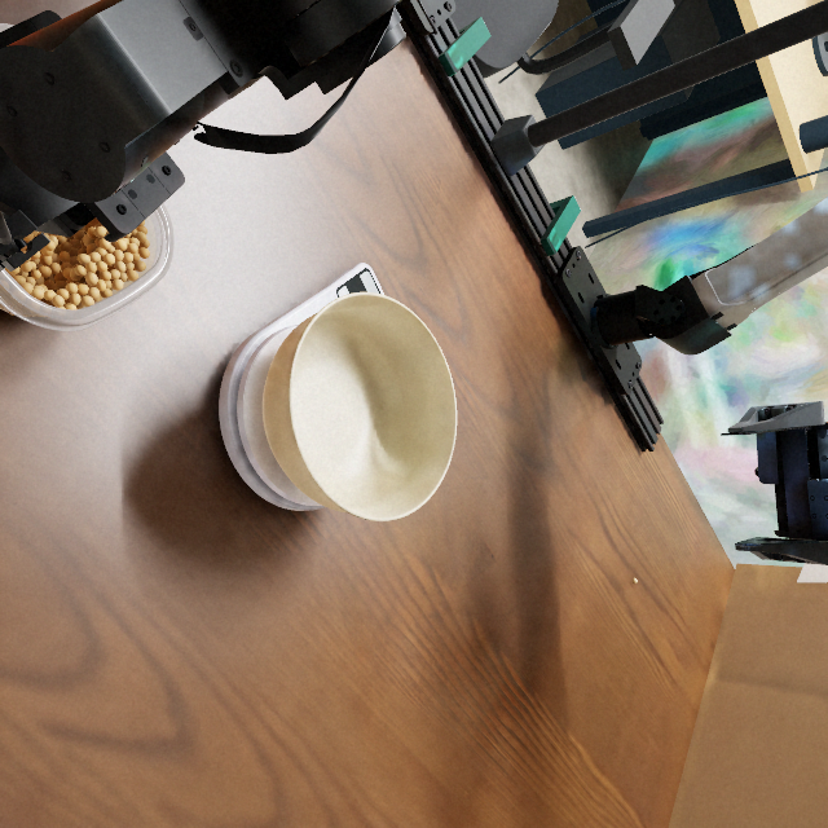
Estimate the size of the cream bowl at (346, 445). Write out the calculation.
True span: about 16.5 cm
Edges: (359, 292), (359, 517)
Span in the image = 517 - 292 = 225 px
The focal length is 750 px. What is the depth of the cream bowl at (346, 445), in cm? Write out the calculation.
Depth = focal length * true span / span in the image = 750 * 16.5 / 225 = 55.0 cm
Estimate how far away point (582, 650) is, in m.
0.894
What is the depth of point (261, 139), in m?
0.285
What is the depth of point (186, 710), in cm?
52.5
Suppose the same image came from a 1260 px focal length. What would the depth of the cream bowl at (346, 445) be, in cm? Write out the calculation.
Depth = focal length * true span / span in the image = 1260 * 16.5 / 225 = 92.4 cm
